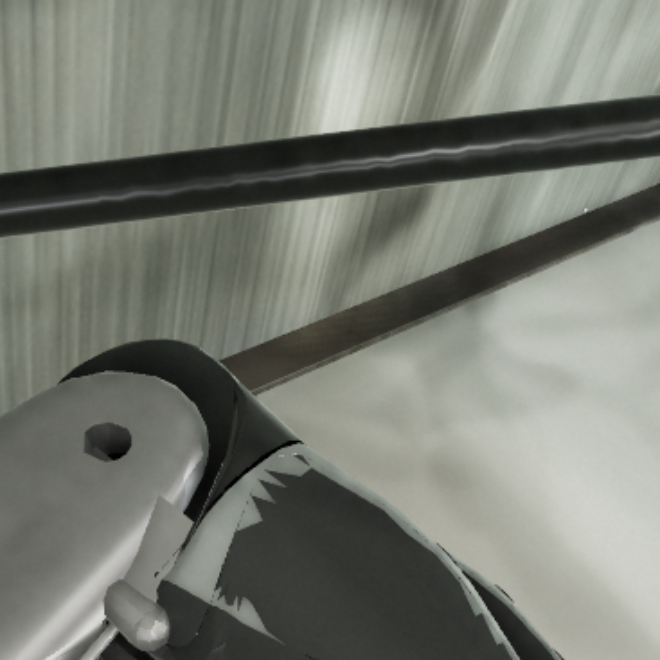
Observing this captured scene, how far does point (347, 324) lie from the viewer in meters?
1.043

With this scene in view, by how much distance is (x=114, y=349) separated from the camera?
63 millimetres

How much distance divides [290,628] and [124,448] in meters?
0.015

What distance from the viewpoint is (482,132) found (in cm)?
35.0

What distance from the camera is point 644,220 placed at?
1269 mm

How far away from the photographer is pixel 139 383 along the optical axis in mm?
57

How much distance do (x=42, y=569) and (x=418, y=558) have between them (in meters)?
0.017

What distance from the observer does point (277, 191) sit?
355mm

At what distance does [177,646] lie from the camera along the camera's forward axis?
50mm

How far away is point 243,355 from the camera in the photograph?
0.989 metres

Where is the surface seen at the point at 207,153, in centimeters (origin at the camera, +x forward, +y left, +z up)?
(35.6, 4.0, 5.8)

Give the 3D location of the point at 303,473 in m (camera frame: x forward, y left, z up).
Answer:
(0.054, 0.001, -0.007)

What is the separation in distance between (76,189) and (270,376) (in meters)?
0.629
